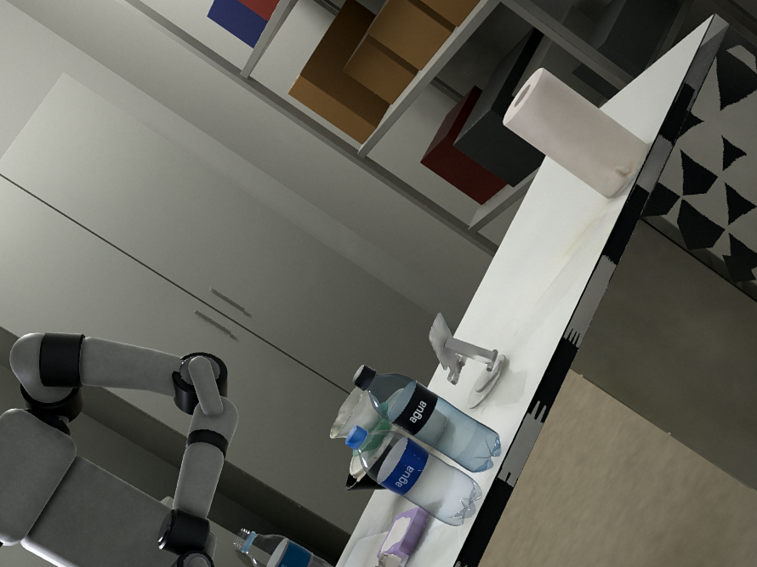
Prompt: From this photo, how wide is the clear bottle at (443,496)?
Response: 0.07 m

Prompt: More than 0.08 m wide: is that true of the bluish bottle at (445,437)? (yes/no)
Response: No

Prompt: Sanity check: how long is the clear bottle at (443,496) really?
Response: 0.17 m

Prompt: How long does the bluish bottle at (445,437) measure from end to end?
Response: 0.19 m

Prompt: Which of the grey phone stand and the clear bottle at (443,496) is at the greater distance from the camera?
Response: The grey phone stand

